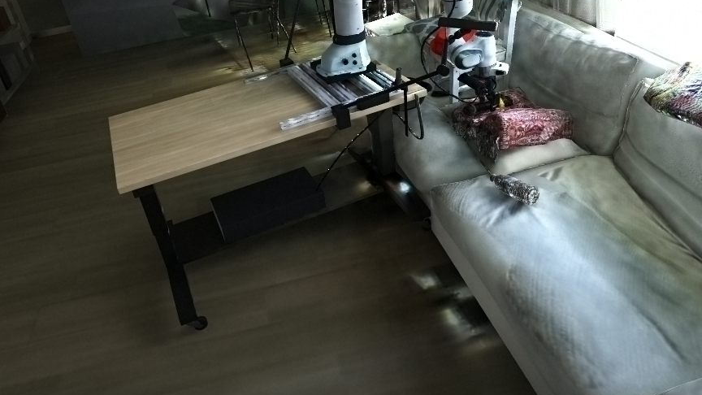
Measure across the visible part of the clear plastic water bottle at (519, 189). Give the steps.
Physical span ≈ 17.8 cm
Edge pixels: (493, 177), (538, 199)
Apparent span = sqrt((538 - 493)^2 + (199 - 177)^2) = 50 px
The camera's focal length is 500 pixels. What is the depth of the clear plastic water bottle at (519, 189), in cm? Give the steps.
Depth = focal length * physical span / apparent span = 500 * 17.8 / 50 = 178.0 cm
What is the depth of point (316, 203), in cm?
224.0
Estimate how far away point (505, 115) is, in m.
1.896
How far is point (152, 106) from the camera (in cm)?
211.1
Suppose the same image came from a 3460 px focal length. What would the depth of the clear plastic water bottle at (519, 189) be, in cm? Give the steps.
Depth = focal length * physical span / apparent span = 3460 * 17.8 / 50 = 1231.8 cm
